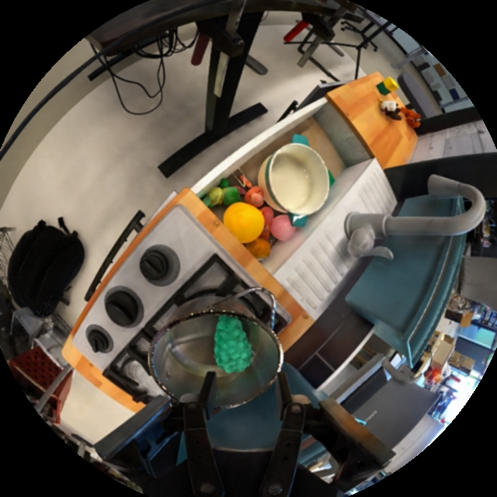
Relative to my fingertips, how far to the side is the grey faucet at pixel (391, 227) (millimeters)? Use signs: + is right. 191
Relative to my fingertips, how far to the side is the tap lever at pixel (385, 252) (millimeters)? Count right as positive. 164
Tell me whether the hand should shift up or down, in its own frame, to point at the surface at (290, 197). up
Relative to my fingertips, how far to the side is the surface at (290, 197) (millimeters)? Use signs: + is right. 84
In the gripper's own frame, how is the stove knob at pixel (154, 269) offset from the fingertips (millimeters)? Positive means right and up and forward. (-98, 82, 55)
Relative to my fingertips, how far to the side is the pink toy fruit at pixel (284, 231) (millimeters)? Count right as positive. 62
